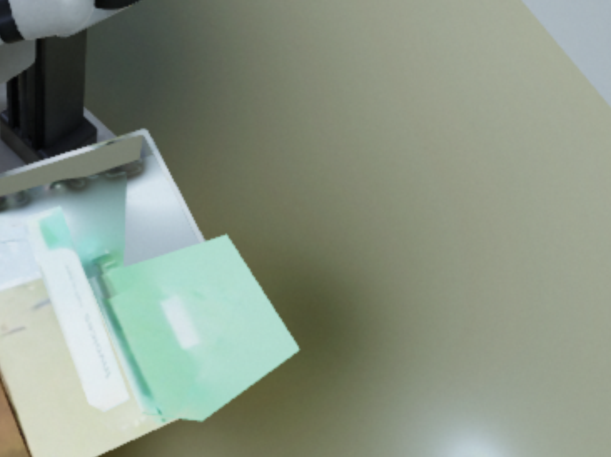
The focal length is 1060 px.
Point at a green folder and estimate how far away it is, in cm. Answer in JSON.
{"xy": [197, 362], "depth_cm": 135.1}
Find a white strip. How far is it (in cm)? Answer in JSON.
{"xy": [49, 236], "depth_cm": 140.9}
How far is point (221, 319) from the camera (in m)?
1.393
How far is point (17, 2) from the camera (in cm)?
111.0
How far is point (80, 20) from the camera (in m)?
1.128
